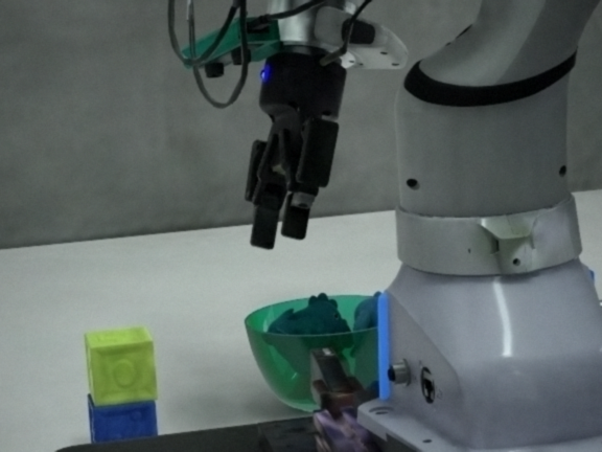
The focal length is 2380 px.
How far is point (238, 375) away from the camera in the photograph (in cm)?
232.3

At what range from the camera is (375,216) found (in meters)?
3.051

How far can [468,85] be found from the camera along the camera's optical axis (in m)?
1.494

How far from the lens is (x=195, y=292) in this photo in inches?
106.05

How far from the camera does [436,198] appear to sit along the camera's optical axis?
151.7 cm

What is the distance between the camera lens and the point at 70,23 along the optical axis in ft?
9.768

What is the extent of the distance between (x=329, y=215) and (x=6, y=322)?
0.595 meters

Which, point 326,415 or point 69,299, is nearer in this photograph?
point 326,415

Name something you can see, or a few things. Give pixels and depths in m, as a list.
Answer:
- dark teal toy (324, 313): 2.144 m
- light green cube (136, 380): 2.044 m

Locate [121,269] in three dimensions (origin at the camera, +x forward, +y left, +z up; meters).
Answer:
(2.844, 0.214, -0.052)

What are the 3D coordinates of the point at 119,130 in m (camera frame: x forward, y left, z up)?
(3.011, 0.229, 0.121)

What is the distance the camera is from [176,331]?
2.519 m

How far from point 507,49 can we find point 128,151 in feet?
5.141

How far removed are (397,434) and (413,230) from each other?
0.429 feet

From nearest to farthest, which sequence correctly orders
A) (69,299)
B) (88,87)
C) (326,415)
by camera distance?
(326,415) < (69,299) < (88,87)

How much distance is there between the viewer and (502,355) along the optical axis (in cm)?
146.1

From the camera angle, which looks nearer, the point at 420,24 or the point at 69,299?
the point at 69,299

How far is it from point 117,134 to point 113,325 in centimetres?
50.2
